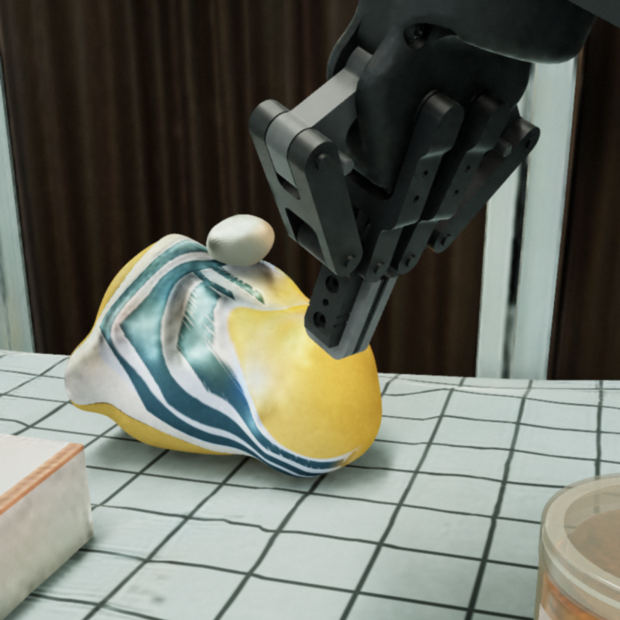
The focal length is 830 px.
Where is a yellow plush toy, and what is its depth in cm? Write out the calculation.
Location: (214, 318)
Edge pixels: (111, 282), (380, 425)
Apparent size = √((380 − 111)² + (425 − 282)²) = 305 px
Real size ≈ 15.5 cm
Distance from the camera = focal length × real size / apparent size = 830 × 15.5 / 305 = 42.2 cm
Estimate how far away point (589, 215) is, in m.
0.581
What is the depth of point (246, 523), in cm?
38.8
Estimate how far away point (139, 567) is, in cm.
35.2
